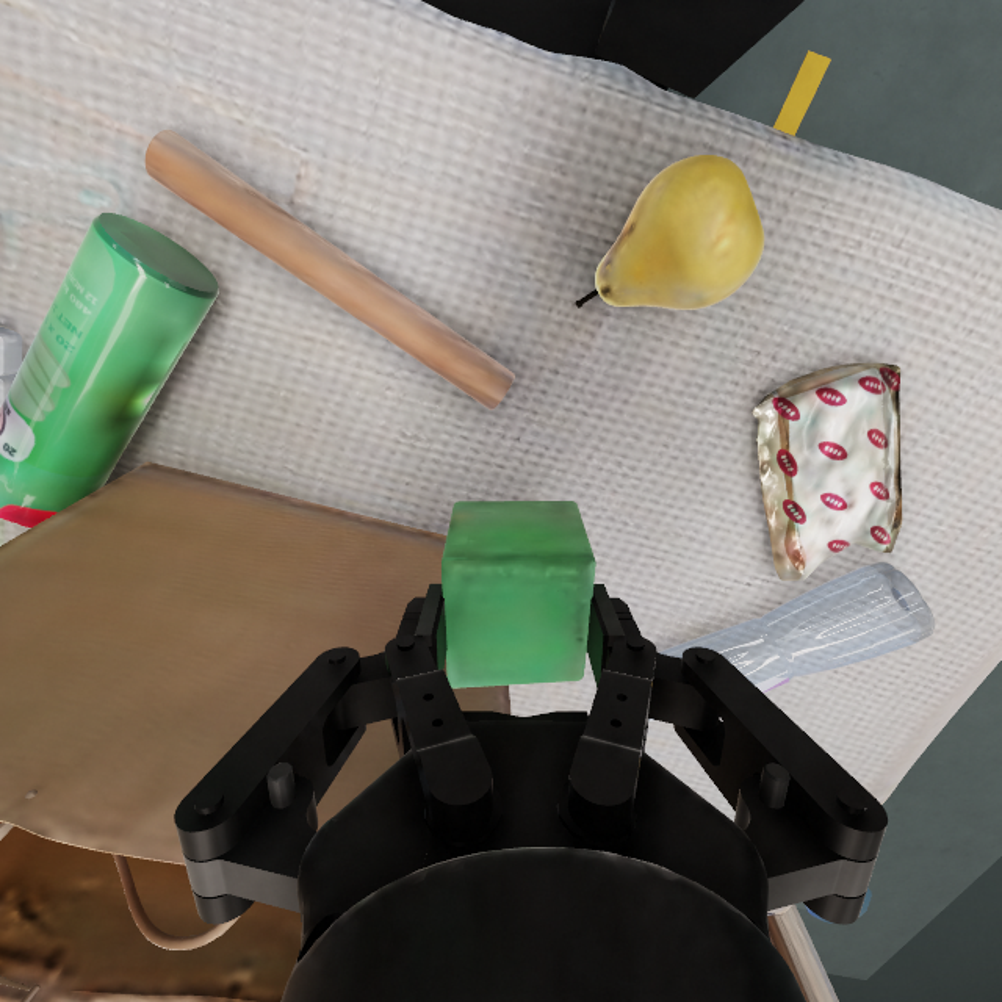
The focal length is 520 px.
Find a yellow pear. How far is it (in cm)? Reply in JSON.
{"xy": [694, 198], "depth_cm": 26.5}
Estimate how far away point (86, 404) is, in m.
0.317
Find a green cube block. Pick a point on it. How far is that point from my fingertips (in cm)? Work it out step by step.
Where the fingertips would meet: pixel (516, 611), depth: about 19.2 cm
Green cube block: pixel (490, 578), depth: about 17.6 cm
Ahead = object depth - fingertip depth = 17.6 - 19.2 = -1.6 cm
Right of the fingertips: about -0.9 cm
Down from the fingertips: about -1.5 cm
Distance = sqrt(ahead^2 + right^2 + down^2) = sqrt((-1.6)^2 + (-0.9)^2 + (-1.5)^2) = 2.4 cm
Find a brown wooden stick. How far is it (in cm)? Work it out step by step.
Position in the image: (437, 348)
Edge pixels: (313, 289), (340, 250)
Size in pixels = sqrt((340 - 313)^2 + (289 - 250)^2) = 47 px
Physical size: about 2.9 cm
Distance from the camera = focal length * physical size / size in pixels = 520 * 2.9 / 47 = 32.1 cm
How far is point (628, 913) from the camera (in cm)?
5.8
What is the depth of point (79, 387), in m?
0.309
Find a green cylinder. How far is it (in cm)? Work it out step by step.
Position in the image: (58, 414)
Edge pixels: (21, 525), (165, 236)
Size in pixels = sqrt((165 - 21)^2 + (525 - 236)^2) = 323 px
Physical size: about 21.4 cm
Distance from the camera = focal length * physical size / size in pixels = 520 * 21.4 / 323 = 34.5 cm
